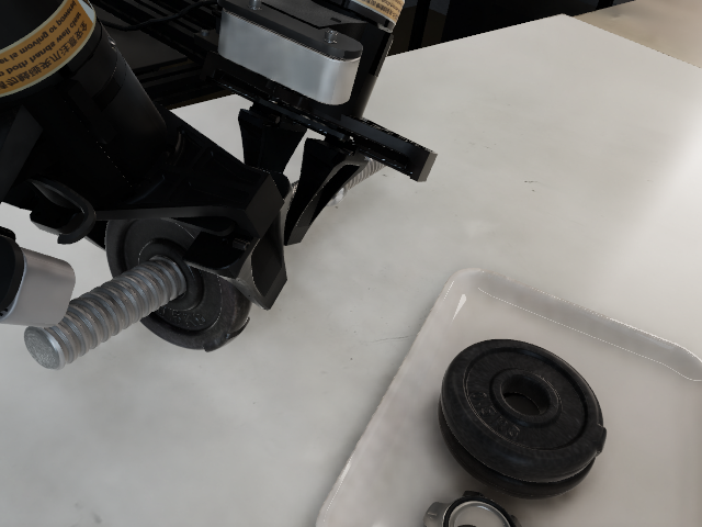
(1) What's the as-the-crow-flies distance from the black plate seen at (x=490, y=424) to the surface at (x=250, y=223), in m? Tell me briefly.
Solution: Around 0.177 meters, point to point.
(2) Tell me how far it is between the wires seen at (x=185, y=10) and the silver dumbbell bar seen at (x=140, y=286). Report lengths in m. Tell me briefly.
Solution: My estimate is 0.569 meters.
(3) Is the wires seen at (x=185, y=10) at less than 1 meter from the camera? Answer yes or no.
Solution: yes
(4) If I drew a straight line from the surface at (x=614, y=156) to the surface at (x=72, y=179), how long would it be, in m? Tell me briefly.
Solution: Estimated: 0.607 meters.
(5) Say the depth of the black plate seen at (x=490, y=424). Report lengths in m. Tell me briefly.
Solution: 0.330 meters, roughly.
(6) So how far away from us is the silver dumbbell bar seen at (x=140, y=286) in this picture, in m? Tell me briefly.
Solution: That's 0.305 meters.
